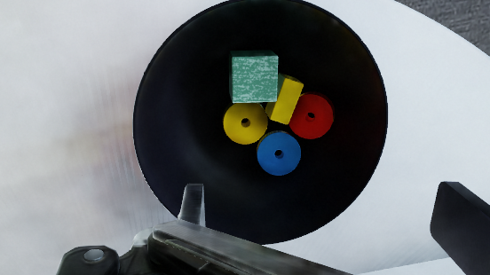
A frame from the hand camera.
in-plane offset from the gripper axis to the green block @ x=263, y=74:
Left 4mm; up 20mm.
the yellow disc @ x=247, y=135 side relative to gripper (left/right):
Left.
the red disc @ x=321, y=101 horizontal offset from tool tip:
Right 42mm.
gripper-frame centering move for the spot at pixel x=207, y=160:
Left 45mm; down 55mm.
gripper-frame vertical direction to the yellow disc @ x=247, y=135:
Down.
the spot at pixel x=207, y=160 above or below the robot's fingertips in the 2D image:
Above.
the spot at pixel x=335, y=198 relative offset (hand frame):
Right 53mm; down 70mm; forward 143mm.
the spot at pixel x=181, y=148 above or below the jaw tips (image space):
Above.
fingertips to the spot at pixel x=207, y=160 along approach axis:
187mm.
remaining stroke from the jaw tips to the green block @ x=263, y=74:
158mm.
